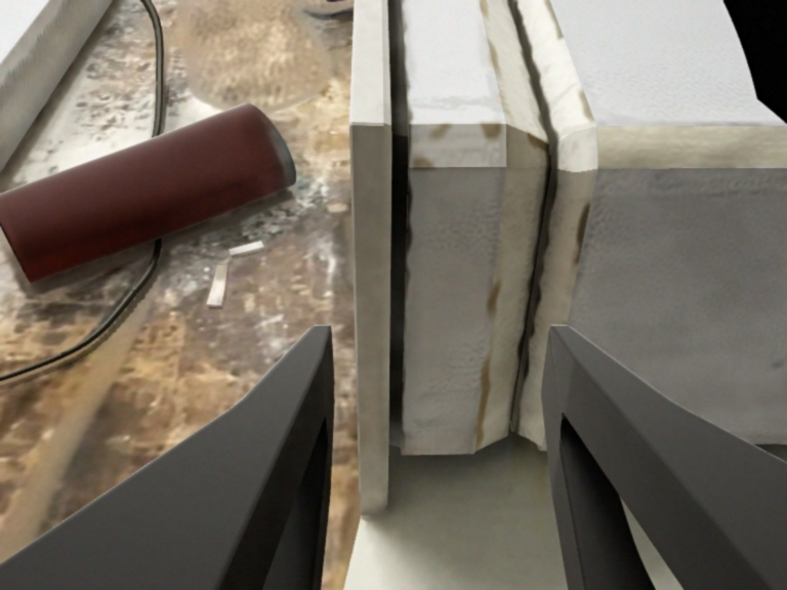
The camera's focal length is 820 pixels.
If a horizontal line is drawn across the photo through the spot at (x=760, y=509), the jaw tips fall above it.
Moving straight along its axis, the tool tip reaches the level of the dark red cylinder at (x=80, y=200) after 159mm.
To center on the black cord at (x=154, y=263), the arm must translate left.
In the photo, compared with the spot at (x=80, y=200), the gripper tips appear lower.
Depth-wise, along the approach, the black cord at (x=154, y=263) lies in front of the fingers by 154mm.
